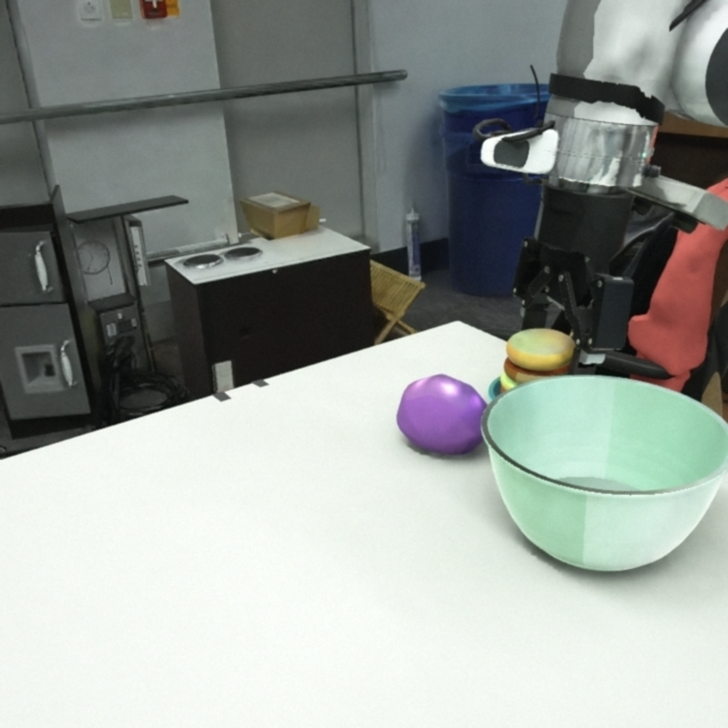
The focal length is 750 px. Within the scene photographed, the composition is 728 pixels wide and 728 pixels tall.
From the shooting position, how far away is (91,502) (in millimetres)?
596

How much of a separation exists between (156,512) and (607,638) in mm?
336

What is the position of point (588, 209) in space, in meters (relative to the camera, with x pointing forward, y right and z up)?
(0.595, 0.177, 0.123)

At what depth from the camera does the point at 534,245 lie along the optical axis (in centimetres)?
69.3

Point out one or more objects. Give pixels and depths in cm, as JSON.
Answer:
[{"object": "shiny purple ovoid", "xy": [426, 408], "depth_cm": 60.8}, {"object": "cardboard box", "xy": [276, 222], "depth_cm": 255.1}, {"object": "green bowl", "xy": [592, 503], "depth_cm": 44.0}]

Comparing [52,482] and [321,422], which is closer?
[52,482]

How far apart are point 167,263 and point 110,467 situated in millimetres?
1840

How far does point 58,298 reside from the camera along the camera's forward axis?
2.141 m

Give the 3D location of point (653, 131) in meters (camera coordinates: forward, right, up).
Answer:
(0.579, 0.223, 0.179)

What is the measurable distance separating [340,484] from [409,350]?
0.890ft

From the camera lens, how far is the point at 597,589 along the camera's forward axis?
48.0 cm

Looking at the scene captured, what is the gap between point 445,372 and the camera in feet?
2.570

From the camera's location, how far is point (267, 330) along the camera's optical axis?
235.6 cm

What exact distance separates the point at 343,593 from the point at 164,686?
122mm

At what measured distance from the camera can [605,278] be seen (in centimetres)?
58.5

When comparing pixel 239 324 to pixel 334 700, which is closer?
pixel 334 700

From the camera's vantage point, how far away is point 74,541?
55.1 centimetres

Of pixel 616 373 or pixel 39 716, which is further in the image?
pixel 616 373
